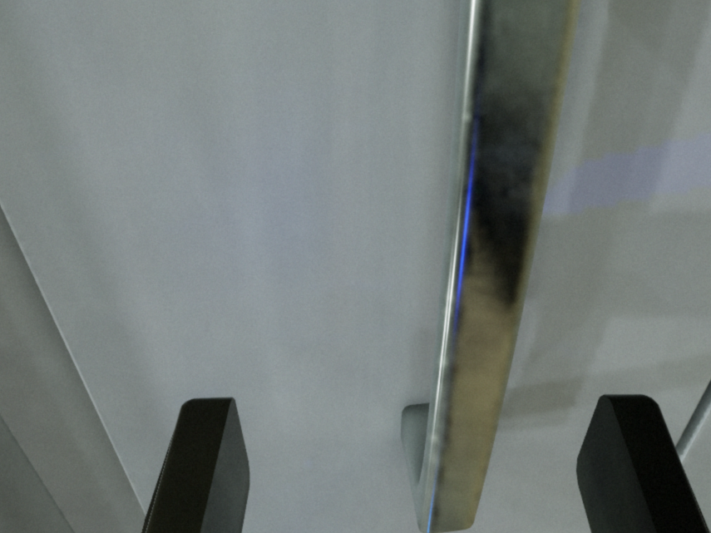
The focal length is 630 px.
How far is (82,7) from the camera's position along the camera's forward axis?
0.09m

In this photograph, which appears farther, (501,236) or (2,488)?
(2,488)

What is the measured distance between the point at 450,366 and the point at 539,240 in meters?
0.04

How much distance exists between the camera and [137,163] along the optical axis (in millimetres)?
111

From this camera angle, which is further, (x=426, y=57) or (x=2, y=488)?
(x=2, y=488)

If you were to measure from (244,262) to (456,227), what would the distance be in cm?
5.5

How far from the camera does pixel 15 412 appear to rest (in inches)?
6.98

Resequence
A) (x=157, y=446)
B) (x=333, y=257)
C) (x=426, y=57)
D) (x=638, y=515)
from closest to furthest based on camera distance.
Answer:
(x=638, y=515), (x=426, y=57), (x=333, y=257), (x=157, y=446)

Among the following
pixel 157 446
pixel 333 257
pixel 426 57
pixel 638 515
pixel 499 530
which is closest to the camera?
pixel 638 515

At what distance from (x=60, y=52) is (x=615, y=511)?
0.10 m

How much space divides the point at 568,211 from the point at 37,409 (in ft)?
0.49

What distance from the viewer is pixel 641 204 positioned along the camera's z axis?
130 mm

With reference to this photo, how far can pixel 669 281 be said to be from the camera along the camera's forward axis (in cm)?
14.6

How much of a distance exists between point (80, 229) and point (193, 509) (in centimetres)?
6.4

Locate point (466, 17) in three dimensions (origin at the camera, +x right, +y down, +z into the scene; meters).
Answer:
(0.013, -0.028, 0.071)

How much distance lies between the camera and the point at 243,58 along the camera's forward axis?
10.1 cm

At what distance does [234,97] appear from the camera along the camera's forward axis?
0.10m

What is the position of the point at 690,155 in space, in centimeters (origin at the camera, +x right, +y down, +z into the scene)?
(6.7, -2.2, 12.3)

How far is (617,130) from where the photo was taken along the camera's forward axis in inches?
4.63

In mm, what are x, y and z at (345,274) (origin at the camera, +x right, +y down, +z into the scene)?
(-2, 2, 134)

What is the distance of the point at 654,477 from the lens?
7.8 centimetres

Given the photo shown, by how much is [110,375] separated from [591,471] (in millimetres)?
105

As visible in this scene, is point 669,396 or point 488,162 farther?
point 669,396
